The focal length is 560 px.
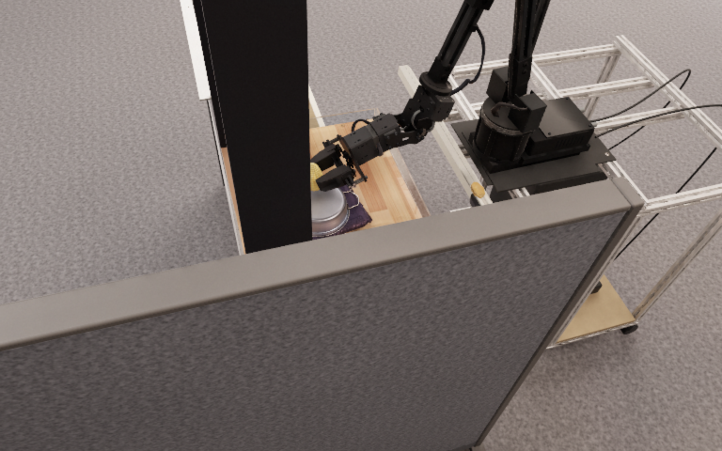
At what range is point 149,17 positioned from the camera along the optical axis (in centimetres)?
227.6

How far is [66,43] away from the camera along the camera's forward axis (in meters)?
2.13

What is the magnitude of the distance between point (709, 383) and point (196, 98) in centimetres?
177.6

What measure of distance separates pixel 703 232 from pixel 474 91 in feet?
3.64

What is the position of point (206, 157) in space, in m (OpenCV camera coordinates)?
(-0.496, -0.219, 1.789)

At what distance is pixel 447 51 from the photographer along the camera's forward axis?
0.74m

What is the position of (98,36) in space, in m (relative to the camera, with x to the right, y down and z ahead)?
(-1.023, -0.738, 2.174)

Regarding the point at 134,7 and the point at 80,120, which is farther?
the point at 134,7

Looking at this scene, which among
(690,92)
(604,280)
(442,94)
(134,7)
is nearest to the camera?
(442,94)

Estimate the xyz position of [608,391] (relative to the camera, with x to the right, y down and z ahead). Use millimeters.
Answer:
(604, 405, 1362)

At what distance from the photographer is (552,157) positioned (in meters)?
0.97

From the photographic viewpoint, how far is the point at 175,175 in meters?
1.73

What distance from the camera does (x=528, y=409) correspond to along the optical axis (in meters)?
1.32

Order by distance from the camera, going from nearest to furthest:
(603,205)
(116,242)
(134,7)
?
1. (603,205)
2. (116,242)
3. (134,7)

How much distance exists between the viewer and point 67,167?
5.667ft

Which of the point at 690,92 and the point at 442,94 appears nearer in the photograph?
the point at 442,94

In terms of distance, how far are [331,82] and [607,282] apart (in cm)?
118.7

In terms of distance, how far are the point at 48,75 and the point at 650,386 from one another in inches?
84.80

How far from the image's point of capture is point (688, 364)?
4.660 feet

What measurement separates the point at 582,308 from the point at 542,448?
0.36 meters

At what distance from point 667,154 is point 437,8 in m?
1.14

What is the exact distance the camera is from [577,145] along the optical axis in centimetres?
96.9

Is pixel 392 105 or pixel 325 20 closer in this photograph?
pixel 392 105
